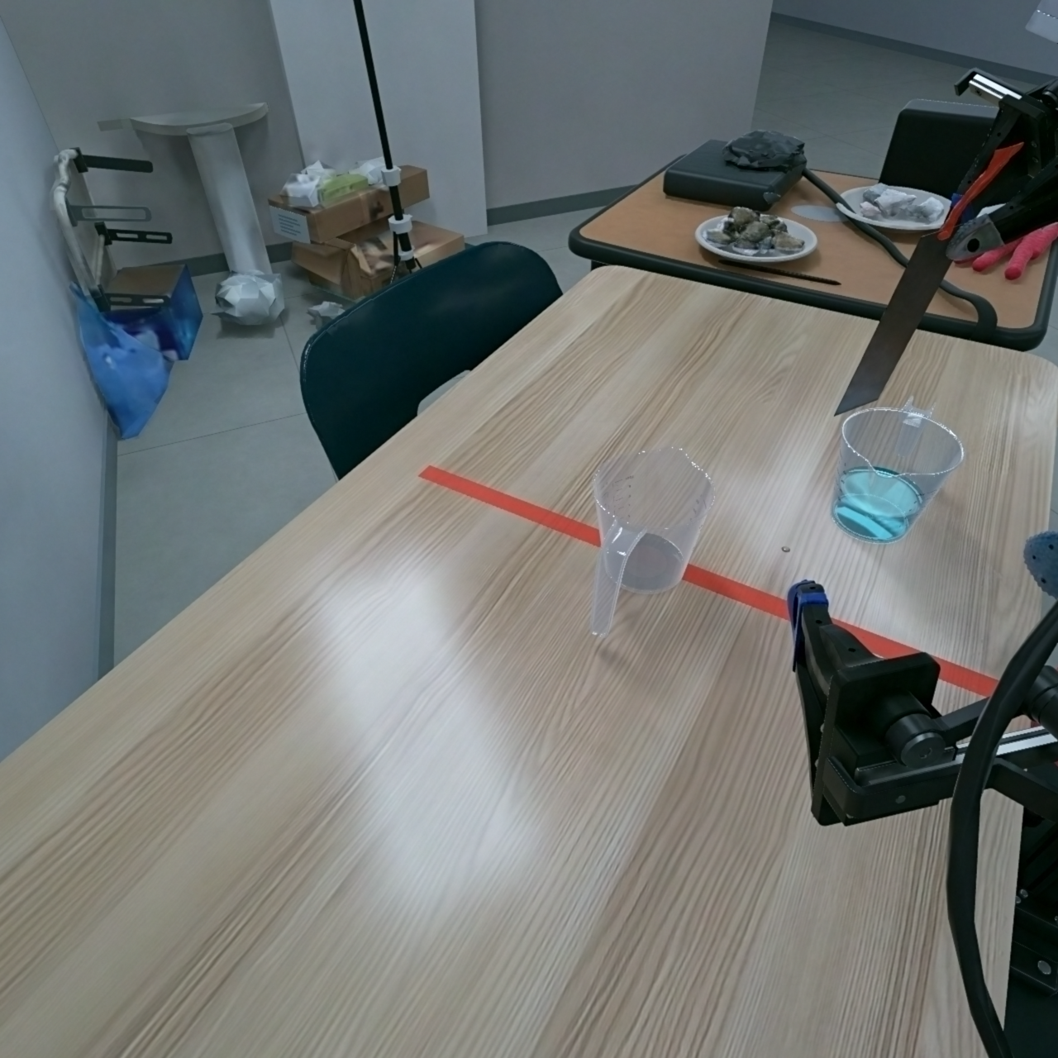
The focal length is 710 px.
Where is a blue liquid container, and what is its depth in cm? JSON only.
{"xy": [880, 490], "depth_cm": 57.5}
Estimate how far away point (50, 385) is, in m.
1.620
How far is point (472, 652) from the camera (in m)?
0.547
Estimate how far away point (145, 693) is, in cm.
52.5
